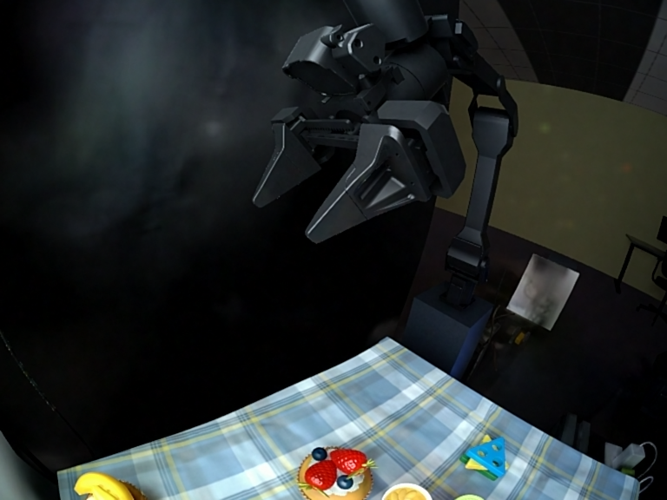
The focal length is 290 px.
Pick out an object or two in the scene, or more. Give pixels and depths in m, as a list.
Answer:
- blue triangle (491, 451): 0.225 m
- strawberry cupcake (328, 481): 0.171 m

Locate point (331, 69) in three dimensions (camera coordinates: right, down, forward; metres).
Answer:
(-0.001, -0.116, 0.160)

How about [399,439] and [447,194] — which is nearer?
[447,194]

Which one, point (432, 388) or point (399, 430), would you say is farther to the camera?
point (432, 388)

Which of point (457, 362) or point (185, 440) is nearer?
point (185, 440)

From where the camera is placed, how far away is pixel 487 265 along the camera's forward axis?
1.621 ft

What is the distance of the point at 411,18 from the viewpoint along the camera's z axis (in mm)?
165

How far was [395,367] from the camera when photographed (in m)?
0.388

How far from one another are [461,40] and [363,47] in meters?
0.138

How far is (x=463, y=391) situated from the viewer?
1.125ft

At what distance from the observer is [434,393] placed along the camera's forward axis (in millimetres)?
342

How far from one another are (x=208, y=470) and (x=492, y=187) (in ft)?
1.889

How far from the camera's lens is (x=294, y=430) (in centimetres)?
27.8

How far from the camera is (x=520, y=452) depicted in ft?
0.782

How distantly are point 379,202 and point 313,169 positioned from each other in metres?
0.112

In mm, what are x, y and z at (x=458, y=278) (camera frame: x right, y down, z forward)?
(252, 57, 540)

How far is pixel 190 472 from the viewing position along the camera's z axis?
201 millimetres

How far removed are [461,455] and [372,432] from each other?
111 mm
